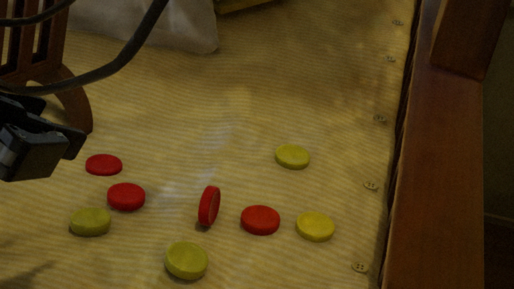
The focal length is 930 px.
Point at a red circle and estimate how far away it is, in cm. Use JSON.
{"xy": [256, 221], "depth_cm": 74.5}
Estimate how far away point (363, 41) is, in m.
1.053
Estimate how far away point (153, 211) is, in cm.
77.0
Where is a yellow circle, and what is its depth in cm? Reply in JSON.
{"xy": [88, 215], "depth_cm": 74.3}
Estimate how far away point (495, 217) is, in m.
2.269
